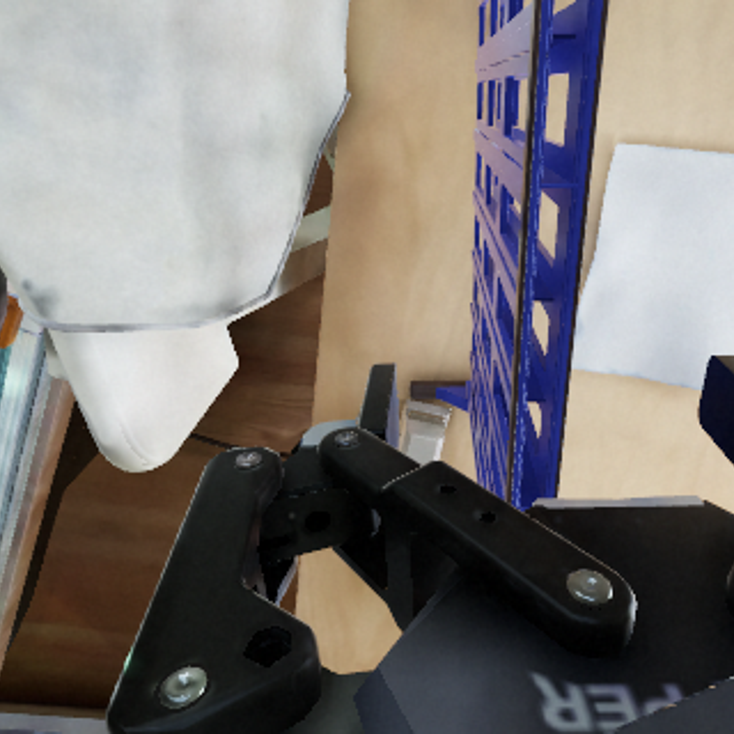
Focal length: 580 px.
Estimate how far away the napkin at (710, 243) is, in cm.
40.1
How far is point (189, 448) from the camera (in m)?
1.343
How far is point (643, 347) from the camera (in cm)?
43.3
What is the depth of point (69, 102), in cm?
21.2
